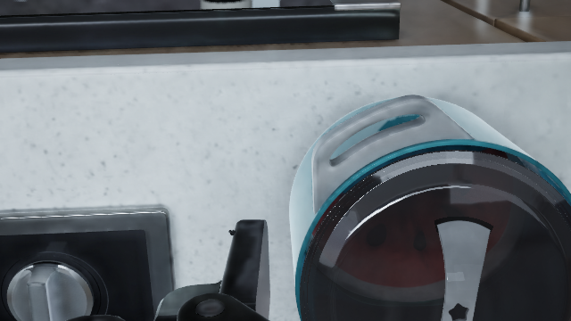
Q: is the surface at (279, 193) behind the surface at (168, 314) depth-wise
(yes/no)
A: Yes.
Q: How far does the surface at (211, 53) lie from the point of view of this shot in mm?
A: 326 millimeters.
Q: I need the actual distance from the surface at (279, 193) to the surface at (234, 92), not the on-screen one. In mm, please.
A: 55 millimeters.
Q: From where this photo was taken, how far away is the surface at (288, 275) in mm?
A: 345 millimeters.
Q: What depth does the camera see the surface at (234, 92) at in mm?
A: 308 millimeters.
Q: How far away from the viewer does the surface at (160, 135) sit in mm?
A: 314 millimeters.
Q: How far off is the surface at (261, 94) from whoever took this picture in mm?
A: 310 millimeters.
